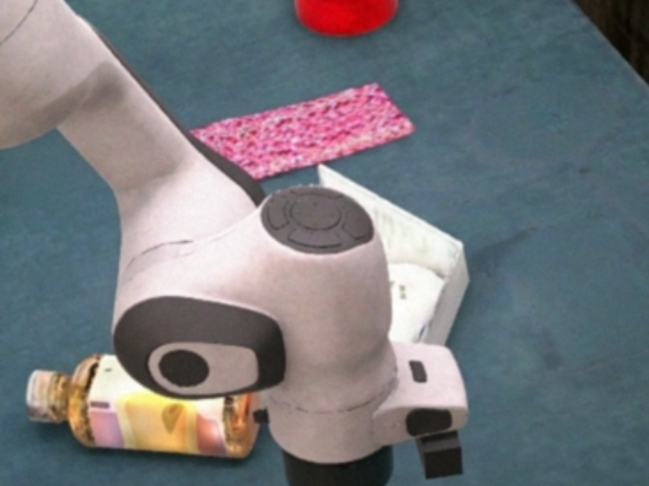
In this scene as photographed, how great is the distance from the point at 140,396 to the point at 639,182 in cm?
52.2

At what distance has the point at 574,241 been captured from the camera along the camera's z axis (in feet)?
7.418

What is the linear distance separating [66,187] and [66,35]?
83.4 centimetres

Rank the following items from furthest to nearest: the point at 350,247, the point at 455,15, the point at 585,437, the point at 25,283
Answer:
the point at 455,15, the point at 25,283, the point at 585,437, the point at 350,247

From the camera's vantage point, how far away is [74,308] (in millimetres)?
2248

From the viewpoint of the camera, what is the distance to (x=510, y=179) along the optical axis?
7.664 feet

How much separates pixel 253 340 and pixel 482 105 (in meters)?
0.823

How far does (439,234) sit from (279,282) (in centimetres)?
58.4

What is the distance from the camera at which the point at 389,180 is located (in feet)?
7.706

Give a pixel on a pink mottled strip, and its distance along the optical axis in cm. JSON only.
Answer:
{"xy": [366, 124], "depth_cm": 241.4}

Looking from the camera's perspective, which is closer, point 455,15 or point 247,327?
point 247,327

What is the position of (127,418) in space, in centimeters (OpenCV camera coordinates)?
(-15.5, 13.8, 207.0)

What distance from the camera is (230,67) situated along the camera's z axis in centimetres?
250.6

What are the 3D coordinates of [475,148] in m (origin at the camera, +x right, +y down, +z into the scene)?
(0.136, -0.085, 2.375)

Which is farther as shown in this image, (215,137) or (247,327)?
(215,137)

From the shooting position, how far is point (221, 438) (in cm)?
206.2

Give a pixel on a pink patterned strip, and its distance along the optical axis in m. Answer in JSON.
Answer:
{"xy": [257, 157], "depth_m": 2.387}

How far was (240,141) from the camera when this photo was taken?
2.407 m

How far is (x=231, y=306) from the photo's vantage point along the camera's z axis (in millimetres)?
1647
